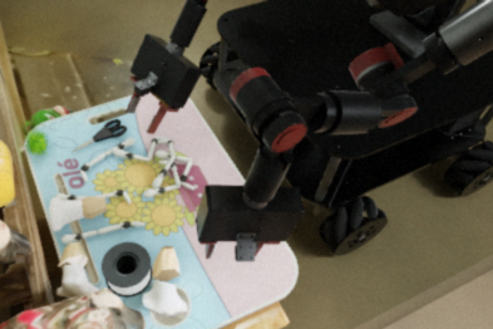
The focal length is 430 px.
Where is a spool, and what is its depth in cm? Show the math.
Pixel: (128, 258)
Opposite edges: (119, 243), (136, 294)
Size in the image = √((136 − 119)² + (294 − 243)²) = 54 px
Physical size ≈ 9.5 cm
Depth = focal length × physical size / size in the image = 430 × 9.5 / 54 = 75.6 cm
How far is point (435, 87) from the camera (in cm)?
97.4
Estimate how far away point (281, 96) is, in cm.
49.3
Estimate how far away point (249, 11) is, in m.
1.14
